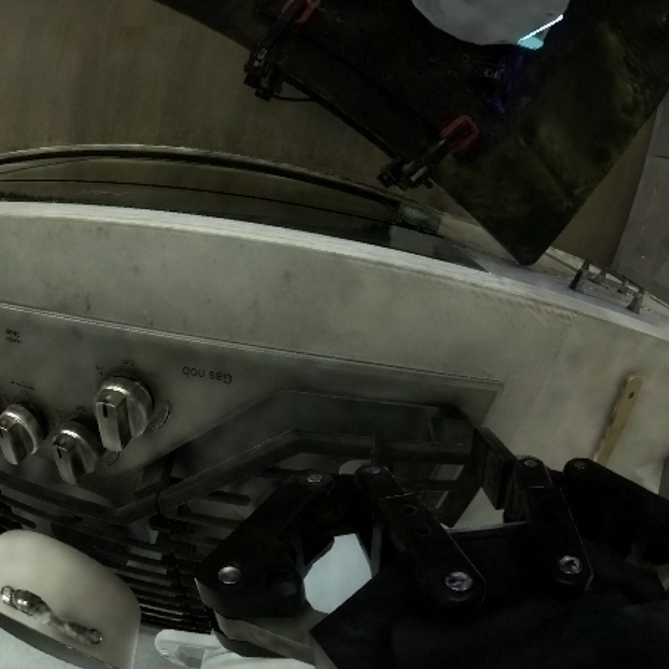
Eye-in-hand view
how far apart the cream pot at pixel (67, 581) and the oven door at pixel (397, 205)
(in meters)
0.540 meters
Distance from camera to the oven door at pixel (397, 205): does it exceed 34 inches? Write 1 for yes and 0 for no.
0
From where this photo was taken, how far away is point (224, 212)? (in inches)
11.7 inches
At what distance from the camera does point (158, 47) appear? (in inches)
32.1 inches
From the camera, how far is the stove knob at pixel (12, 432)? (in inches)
8.2 inches
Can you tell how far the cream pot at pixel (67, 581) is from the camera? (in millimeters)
232 millimeters
